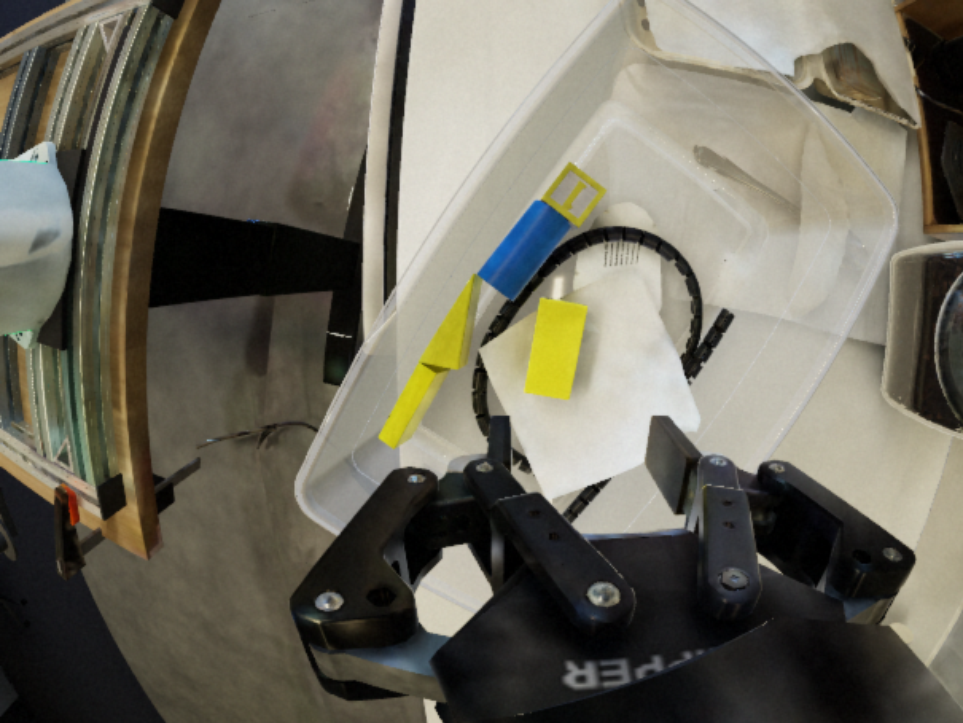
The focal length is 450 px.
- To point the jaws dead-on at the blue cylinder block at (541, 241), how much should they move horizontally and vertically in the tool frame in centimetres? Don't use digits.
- left: one centimetre / up: seven centimetres
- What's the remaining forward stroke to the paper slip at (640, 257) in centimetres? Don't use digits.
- fourteen centimetres
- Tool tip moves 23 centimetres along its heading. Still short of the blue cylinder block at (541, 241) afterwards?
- no
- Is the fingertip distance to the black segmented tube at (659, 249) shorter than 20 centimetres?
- yes
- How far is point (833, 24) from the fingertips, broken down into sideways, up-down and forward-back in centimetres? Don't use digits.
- right: twenty-two centimetres / up: twenty-seven centimetres / forward: eleven centimetres
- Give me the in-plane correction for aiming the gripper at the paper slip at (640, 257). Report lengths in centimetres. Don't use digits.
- right: six centimetres / up: six centimetres
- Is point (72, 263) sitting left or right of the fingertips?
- left
